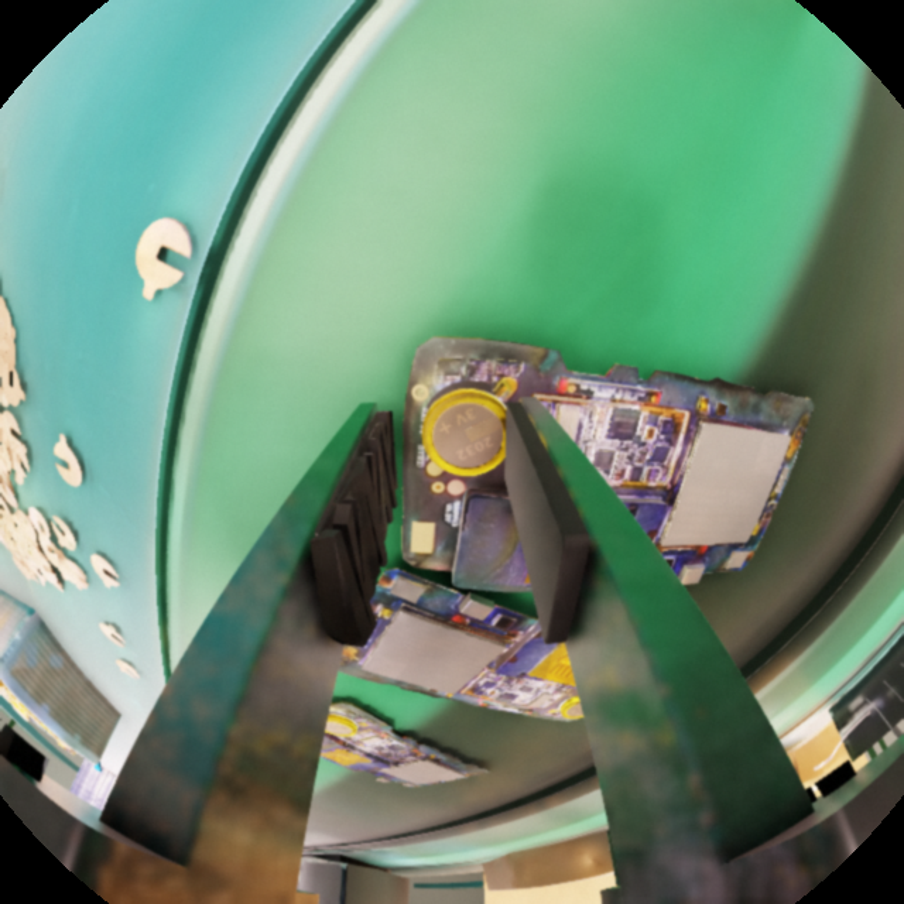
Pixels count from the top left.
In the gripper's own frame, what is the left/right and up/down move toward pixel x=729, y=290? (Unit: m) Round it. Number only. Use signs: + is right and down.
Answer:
0.08, -0.04
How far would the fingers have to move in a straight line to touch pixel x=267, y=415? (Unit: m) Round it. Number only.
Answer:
0.05
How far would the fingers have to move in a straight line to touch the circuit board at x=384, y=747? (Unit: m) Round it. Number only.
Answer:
0.19
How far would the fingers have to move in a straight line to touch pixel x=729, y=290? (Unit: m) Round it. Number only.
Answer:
0.09
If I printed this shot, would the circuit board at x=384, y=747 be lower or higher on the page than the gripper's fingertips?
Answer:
lower
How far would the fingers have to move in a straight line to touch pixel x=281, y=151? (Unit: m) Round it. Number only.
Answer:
0.08
